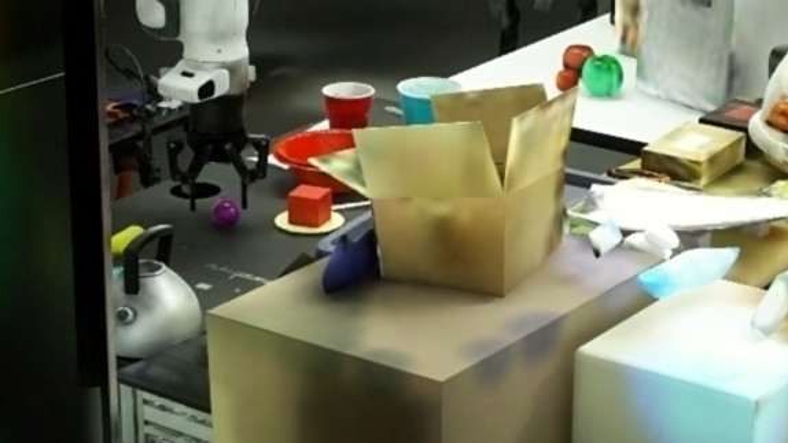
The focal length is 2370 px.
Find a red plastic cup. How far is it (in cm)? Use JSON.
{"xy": [338, 106], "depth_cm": 352.2}
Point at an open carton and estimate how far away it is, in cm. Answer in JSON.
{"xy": [482, 239], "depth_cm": 238.4}
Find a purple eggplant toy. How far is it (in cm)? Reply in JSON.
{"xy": [227, 216], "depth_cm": 325.6}
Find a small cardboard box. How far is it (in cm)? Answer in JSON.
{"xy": [684, 157], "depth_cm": 337.9}
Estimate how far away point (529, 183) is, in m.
2.408
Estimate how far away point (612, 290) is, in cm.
242.6
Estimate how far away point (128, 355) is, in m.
2.845
